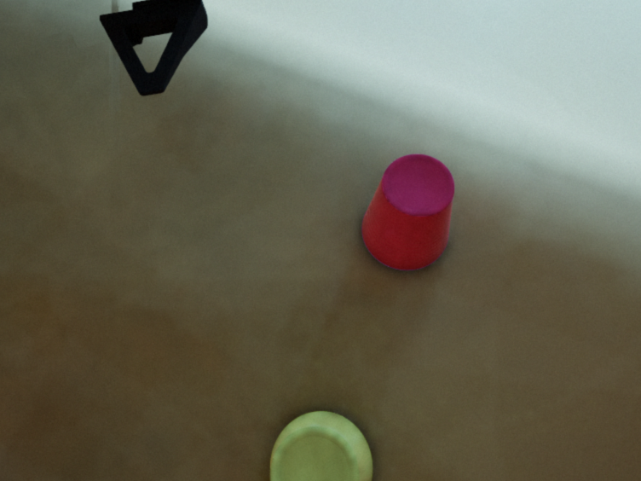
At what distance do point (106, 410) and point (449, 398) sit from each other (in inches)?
10.62

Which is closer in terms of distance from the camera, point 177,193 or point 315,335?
point 315,335

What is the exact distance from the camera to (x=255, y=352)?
1.270ft

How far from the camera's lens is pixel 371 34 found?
507mm

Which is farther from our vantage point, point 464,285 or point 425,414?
point 464,285

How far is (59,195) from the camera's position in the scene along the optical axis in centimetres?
45.2

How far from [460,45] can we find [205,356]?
396mm

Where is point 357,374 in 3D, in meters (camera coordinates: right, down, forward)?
(0.029, 0.106, 0.377)

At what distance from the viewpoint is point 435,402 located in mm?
366

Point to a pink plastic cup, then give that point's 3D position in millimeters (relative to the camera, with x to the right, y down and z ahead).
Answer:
[420, 238], at (76, -2, 360)

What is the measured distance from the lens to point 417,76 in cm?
48.3

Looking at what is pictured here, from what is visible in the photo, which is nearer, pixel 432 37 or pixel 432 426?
pixel 432 426

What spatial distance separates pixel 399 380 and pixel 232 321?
144 millimetres

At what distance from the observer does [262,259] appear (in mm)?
417

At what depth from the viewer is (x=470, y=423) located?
35.9cm

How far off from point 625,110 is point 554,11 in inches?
5.35

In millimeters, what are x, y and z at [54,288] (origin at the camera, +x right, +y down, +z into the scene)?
(-234, 42, 416)

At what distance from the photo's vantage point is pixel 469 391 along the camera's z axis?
36.8 cm
